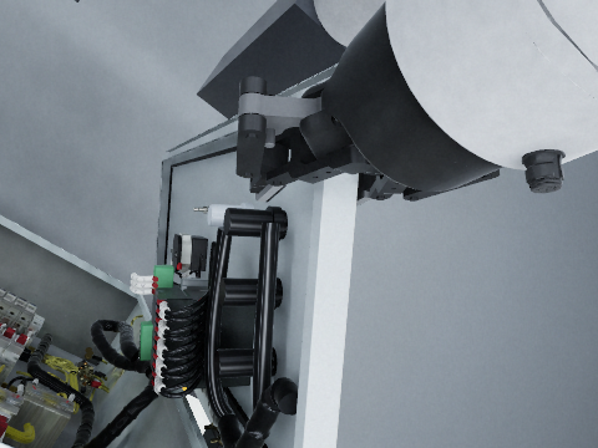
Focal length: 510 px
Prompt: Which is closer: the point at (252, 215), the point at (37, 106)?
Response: The point at (252, 215).

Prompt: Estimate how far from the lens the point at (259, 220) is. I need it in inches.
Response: About 15.4 inches.

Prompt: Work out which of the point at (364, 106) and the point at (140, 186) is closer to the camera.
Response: The point at (364, 106).

